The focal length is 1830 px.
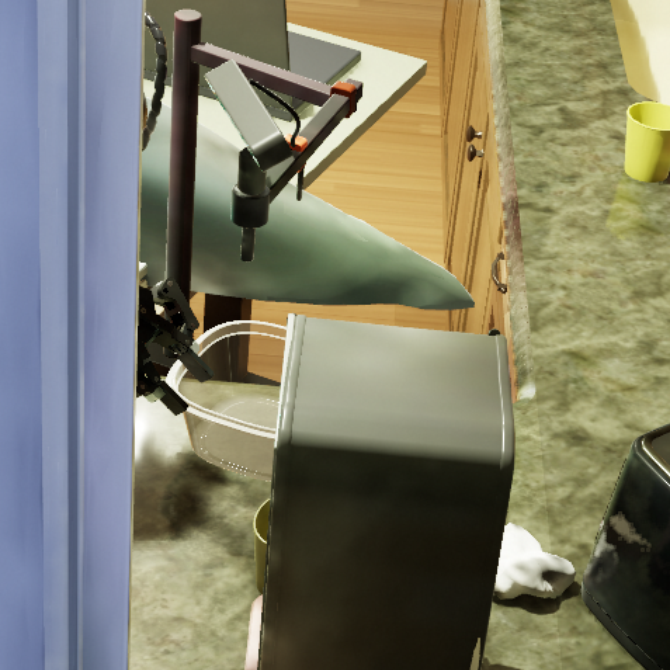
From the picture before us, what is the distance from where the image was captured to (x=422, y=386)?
55.63 inches

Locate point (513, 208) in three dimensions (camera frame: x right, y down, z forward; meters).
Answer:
(0.233, -0.165, 2.400)

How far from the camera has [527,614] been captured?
5.720ft

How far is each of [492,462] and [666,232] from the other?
1.100m

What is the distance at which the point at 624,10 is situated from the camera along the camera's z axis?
3430mm

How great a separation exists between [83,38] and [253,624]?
707 millimetres

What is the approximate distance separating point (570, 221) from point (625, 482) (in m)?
0.756

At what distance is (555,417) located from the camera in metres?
2.014

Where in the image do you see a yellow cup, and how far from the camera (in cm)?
[656,158], 245.9 cm

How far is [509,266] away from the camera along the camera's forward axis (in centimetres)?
229.4

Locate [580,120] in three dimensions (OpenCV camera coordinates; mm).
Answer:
(352, -308, 2628)

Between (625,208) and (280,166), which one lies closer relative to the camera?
(280,166)

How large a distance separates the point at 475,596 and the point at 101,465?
1.034 ft

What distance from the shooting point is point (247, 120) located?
67.05 inches

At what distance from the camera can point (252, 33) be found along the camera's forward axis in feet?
8.917

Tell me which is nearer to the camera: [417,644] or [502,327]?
[417,644]

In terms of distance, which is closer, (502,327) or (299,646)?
(299,646)

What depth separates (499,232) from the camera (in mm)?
2690
